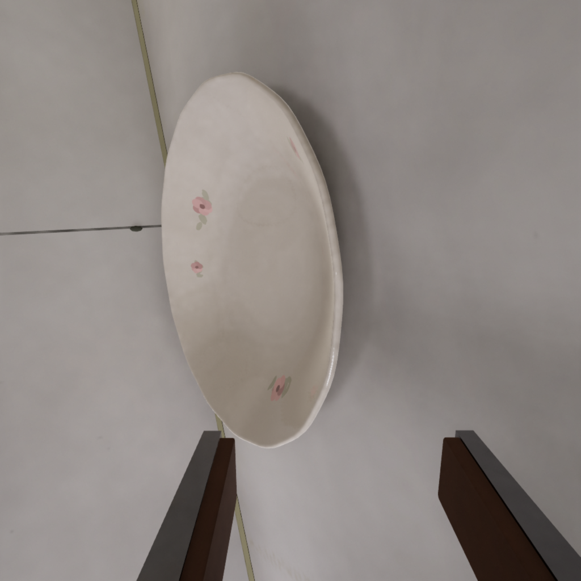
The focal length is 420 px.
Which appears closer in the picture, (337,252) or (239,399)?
(337,252)

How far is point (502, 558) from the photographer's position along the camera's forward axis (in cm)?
6.4

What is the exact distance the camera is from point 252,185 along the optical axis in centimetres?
24.0

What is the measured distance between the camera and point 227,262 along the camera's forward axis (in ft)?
0.914

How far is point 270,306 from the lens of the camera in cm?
24.3

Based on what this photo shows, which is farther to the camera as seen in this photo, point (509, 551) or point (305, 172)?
point (305, 172)

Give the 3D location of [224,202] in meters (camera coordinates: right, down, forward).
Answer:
(-0.041, -0.056, 0.265)

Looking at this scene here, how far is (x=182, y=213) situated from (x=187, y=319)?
2.86 inches

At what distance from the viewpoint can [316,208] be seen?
0.620 ft

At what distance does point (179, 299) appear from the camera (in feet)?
0.970

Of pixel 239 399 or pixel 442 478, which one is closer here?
pixel 442 478

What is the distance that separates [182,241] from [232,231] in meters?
0.043

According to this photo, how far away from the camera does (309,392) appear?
0.606ft

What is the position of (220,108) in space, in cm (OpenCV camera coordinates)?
(-3.6, -9.3, 21.4)

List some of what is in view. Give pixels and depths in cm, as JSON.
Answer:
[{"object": "white plate", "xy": [221, 205], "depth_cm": 26.8}]

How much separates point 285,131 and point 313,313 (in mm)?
86

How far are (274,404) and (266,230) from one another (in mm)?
95

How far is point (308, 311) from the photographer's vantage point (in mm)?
212
